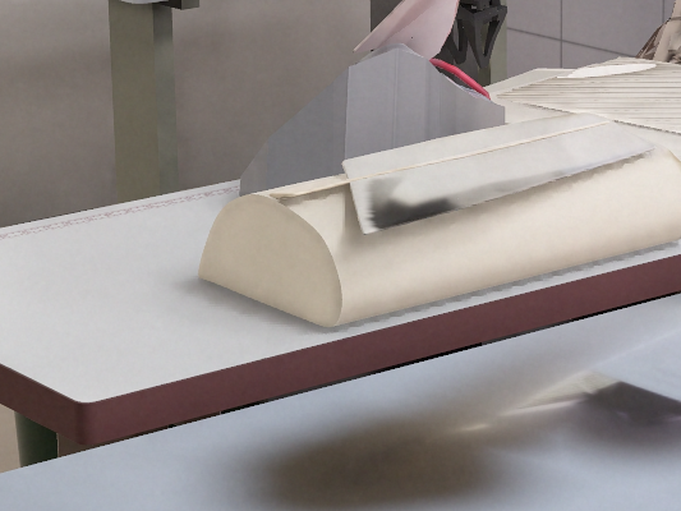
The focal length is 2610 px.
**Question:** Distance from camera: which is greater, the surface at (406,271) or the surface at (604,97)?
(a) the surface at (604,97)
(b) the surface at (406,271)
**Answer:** (a) the surface at (604,97)

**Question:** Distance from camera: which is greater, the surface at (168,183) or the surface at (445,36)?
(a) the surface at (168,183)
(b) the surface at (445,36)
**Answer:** (a) the surface at (168,183)

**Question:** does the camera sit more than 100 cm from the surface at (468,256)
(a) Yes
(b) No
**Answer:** (a) Yes

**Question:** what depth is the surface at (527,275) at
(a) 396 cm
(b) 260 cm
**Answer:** (b) 260 cm

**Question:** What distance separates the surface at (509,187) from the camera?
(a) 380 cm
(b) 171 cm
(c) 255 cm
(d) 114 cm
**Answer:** (c) 255 cm

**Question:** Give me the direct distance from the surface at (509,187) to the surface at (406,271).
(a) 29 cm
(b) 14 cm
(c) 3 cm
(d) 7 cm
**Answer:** (b) 14 cm

